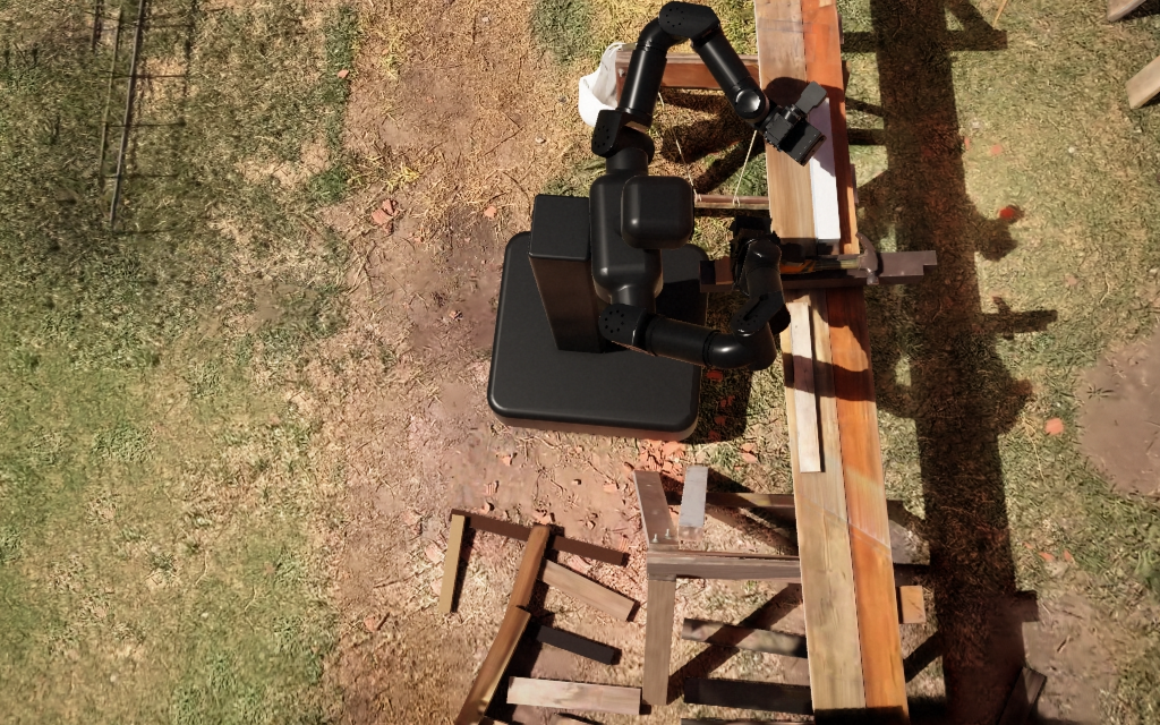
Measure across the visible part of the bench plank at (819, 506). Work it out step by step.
Actual size ≈ 12.4 cm
Opposite edges: (795, 509), (846, 504)
Size in the image = √((846 - 795)² + (509 - 504)²) = 51 px
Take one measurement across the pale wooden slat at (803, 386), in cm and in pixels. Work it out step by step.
Actual size ≈ 43.7 cm
Opposite edges: (797, 302), (810, 473)
Size in the image = √((810 - 797)² + (473 - 302)²) = 171 px
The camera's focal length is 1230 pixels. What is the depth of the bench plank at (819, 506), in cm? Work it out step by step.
Depth = focal length × actual size / size in the image = 1230 × 12.4 / 51 = 299.1 cm
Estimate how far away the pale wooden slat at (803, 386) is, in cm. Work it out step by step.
Depth = focal length × actual size / size in the image = 1230 × 43.7 / 171 = 314.3 cm
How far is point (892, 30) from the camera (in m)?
4.07
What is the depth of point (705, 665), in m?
3.58
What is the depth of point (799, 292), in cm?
315.2
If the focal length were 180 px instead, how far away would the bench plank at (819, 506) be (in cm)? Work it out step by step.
Depth = focal length × actual size / size in the image = 180 × 12.4 / 51 = 43.8 cm
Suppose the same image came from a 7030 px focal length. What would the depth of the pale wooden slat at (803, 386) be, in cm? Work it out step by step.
Depth = focal length × actual size / size in the image = 7030 × 43.7 / 171 = 1796.6 cm
